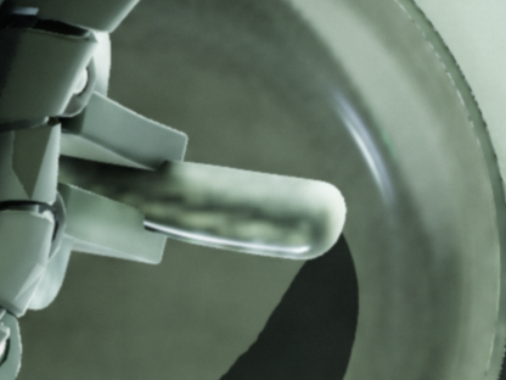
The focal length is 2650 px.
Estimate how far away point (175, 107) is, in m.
0.595
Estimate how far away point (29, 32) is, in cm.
33.8
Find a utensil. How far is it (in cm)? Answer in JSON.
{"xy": [263, 219], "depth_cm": 40.0}
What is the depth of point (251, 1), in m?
0.589
